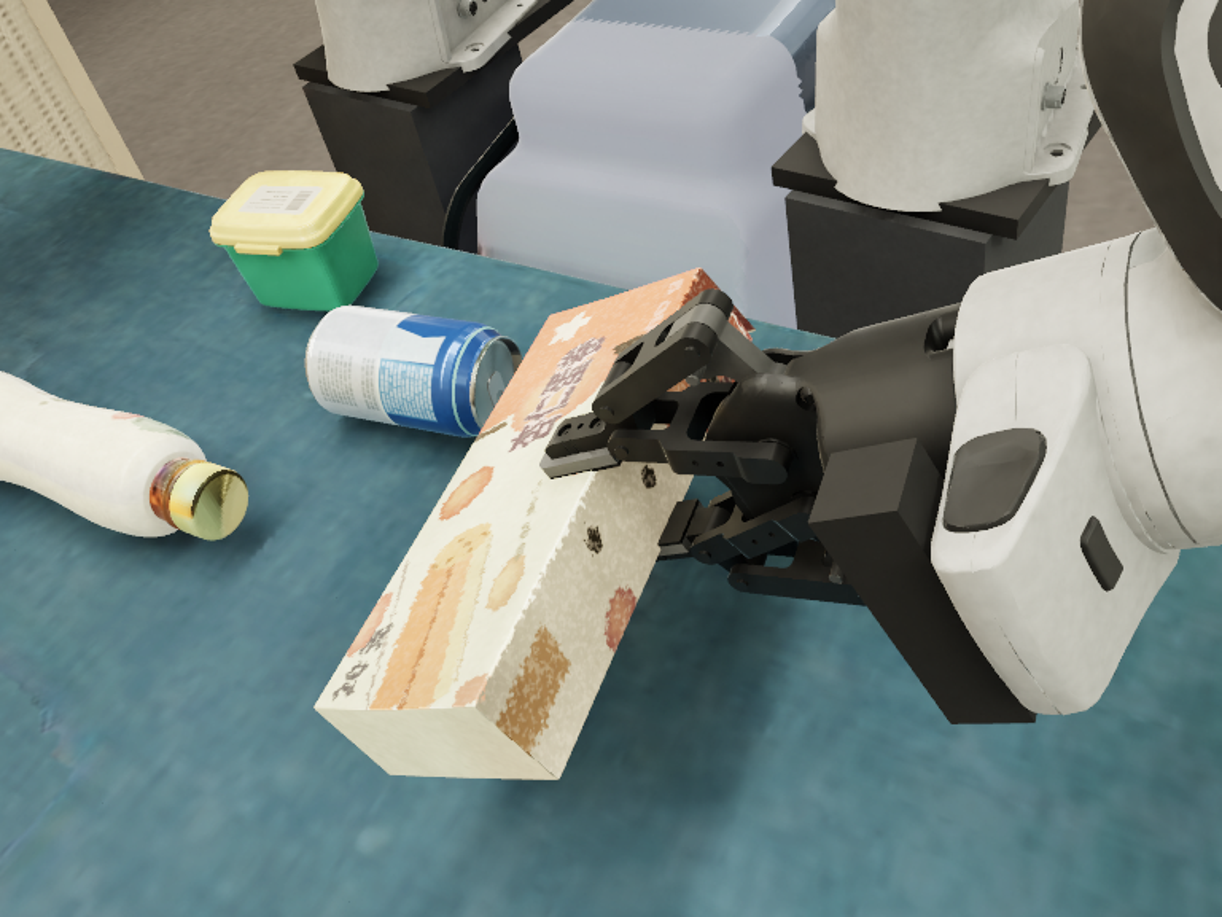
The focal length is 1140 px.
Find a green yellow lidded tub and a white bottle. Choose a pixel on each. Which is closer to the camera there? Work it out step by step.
Green yellow lidded tub: pixel (312, 228), depth ~ 71.4 cm
White bottle: pixel (46, 456), depth ~ 62.5 cm
Depths: 62.5 < 71.4
Closer to the camera: white bottle
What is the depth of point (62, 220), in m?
0.94
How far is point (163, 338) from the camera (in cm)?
78.7
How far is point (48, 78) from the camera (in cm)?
161.1
